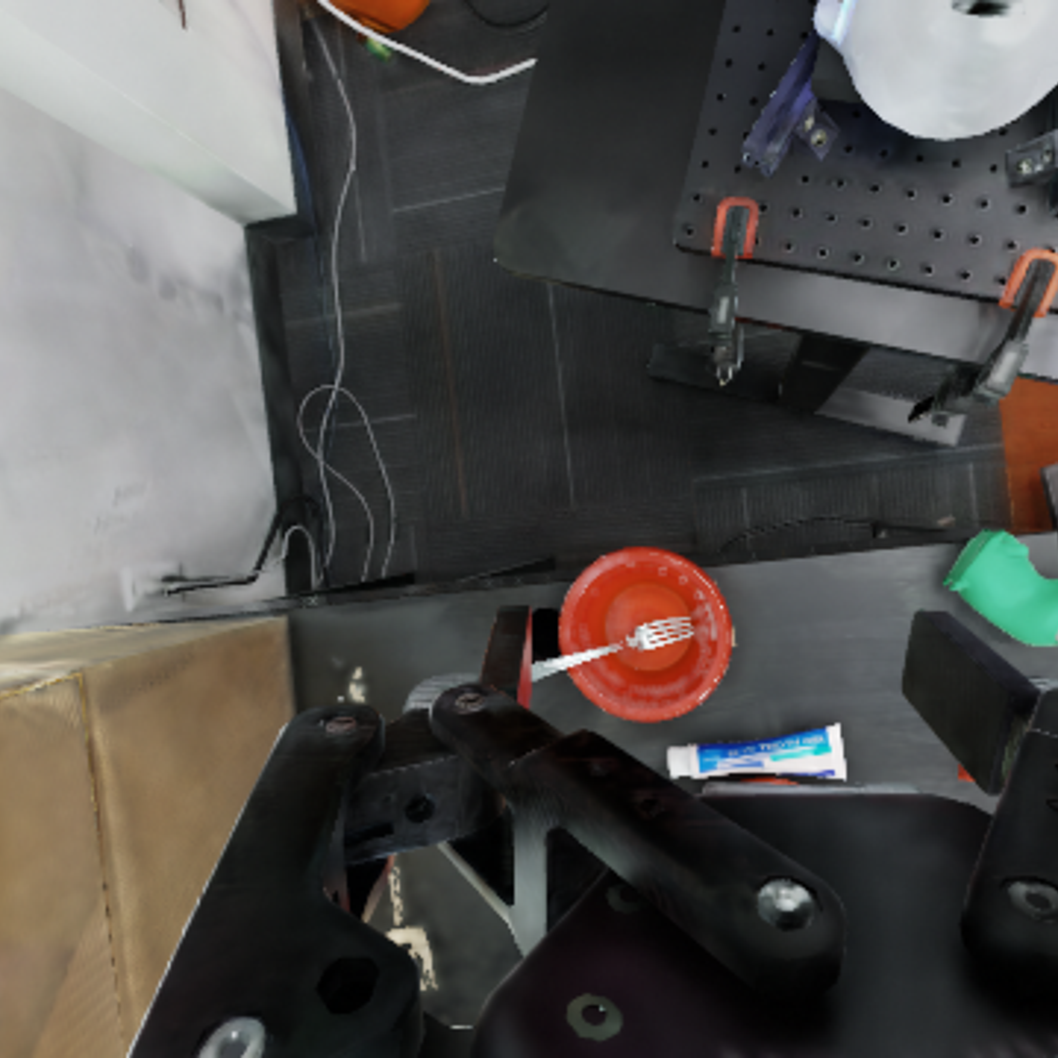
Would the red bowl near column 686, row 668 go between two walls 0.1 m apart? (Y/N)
N
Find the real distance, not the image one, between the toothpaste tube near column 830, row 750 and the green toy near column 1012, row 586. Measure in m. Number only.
0.233
